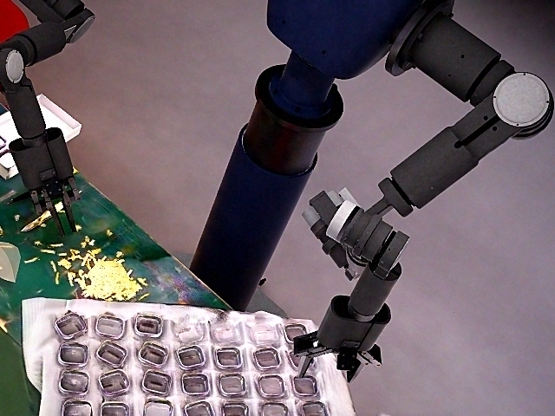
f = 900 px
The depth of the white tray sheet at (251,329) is 1.69 m.
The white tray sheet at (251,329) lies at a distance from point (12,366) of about 0.44 m.
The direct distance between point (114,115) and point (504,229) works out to 1.41 m.
